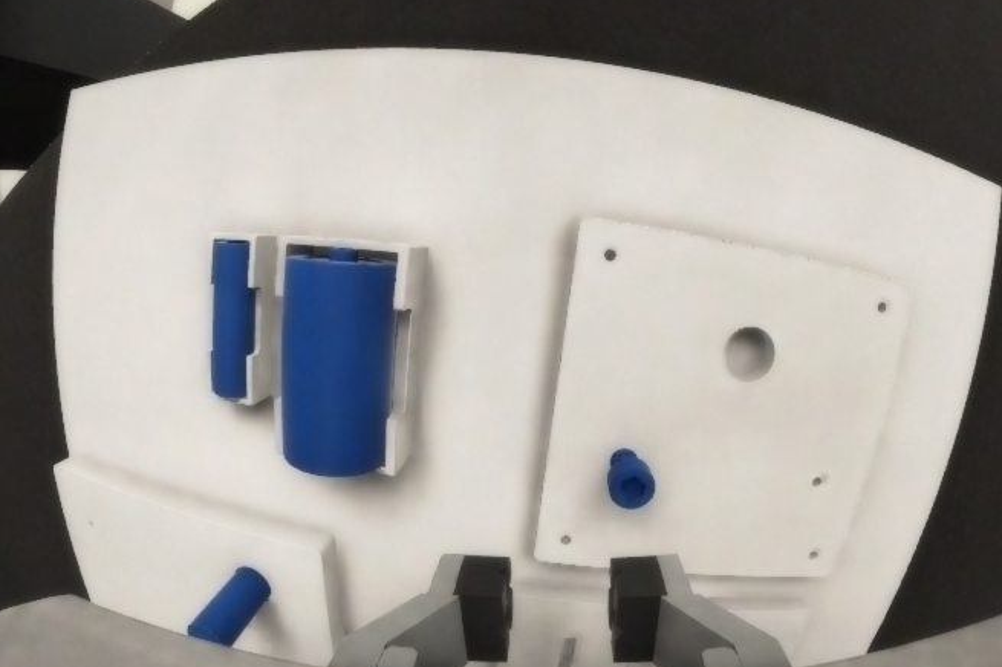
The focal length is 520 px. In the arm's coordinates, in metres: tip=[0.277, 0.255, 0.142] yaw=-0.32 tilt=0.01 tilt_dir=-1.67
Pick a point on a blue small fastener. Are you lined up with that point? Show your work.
Blue small fastener: pixel (626, 470)
Where the gripper would land: (560, 486)
Error right in the image ≈ 0.017 m
Error up in the image ≈ 0.014 m
Image right, in the arm's axes = (cos(yaw), sin(yaw)) = (cos(-0.32), sin(-0.32)) = (0.949, -0.315)
Image up, in the arm's axes = (-sin(yaw), cos(yaw)) = (0.315, 0.949)
Move = error right * image right + error up * image up = 0.017 * (0.949, -0.315) + 0.014 * (0.315, 0.949) = (0.021, 0.008) m
Target = tip + move = (0.277, 0.255) + (0.021, 0.008) = (0.298, 0.263) m
Distance to move = sqrt(0.021^2 + 0.008^2) = 0.022 m
Lined up (within 0.02 m)? 0.022 >= 0.02, so no
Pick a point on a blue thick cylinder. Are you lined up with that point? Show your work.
Blue thick cylinder: pixel (338, 424)
Where the gripper would land: (560, 486)
Error right in the image ≈ -0.058 m
Error up in the image ≈ 0.027 m
Image right, in the arm's axes = (cos(yaw), sin(yaw)) = (cos(-0.32), sin(-0.32)) = (0.949, -0.315)
Image up, in the arm's axes = (-sin(yaw), cos(yaw)) = (0.315, 0.949)
Move = error right * image right + error up * image up = -0.058 * (0.949, -0.315) + 0.027 * (0.315, 0.949) = (-0.047, 0.044) m
Target = tip + move = (0.277, 0.255) + (-0.047, 0.044) = (0.230, 0.299) m
Distance to move = sqrt((-0.047)^2 + 0.044^2) = 0.064 m
Lined up (within 0.02 m)? 0.064 >= 0.02, so no
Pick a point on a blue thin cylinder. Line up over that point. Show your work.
Blue thin cylinder: pixel (233, 306)
Where the gripper would land: (560, 486)
Error right in the image ≈ -0.100 m
Error up in the image ≈ 0.058 m
Image right, in the arm's axes = (cos(yaw), sin(yaw)) = (cos(-0.32), sin(-0.32)) = (0.949, -0.315)
Image up, in the arm's axes = (-sin(yaw), cos(yaw)) = (0.315, 0.949)
Move = error right * image right + error up * image up = -0.100 * (0.949, -0.315) + 0.058 * (0.315, 0.949) = (-0.077, 0.087) m
Target = tip + move = (0.277, 0.255) + (-0.077, 0.087) = (0.200, 0.342) m
Distance to move = sqrt((-0.077)^2 + 0.087^2) = 0.116 m
Lined up already (within 0.02 m)? 0.116 >= 0.02, so no
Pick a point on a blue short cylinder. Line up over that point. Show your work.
Blue short cylinder: pixel (236, 617)
Where the gripper would land: (560, 486)
Error right in the image ≈ -0.110 m
Error up in the image ≈ -0.043 m
Image right, in the arm's axes = (cos(yaw), sin(yaw)) = (cos(-0.32), sin(-0.32)) = (0.949, -0.315)
Image up, in the arm's axes = (-sin(yaw), cos(yaw)) = (0.315, 0.949)
Move = error right * image right + error up * image up = -0.110 * (0.949, -0.315) + (-0.043) * (0.315, 0.949) = (-0.118, -0.006) m
Target = tip + move = (0.277, 0.255) + (-0.118, -0.006) = (0.159, 0.249) m
Distance to move = sqrt((-0.118)^2 + (-0.006)^2) = 0.118 m
Lined up already (within 0.02 m)? 0.118 >= 0.02, so no
